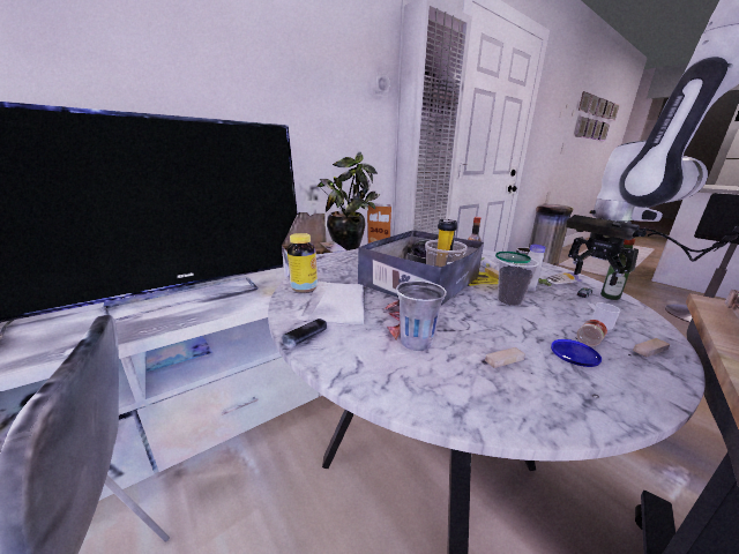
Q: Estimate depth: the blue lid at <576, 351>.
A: 620 mm
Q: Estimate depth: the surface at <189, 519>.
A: 986 mm
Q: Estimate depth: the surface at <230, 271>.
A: 1211 mm
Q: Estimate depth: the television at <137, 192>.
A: 984 mm
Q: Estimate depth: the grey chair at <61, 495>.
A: 466 mm
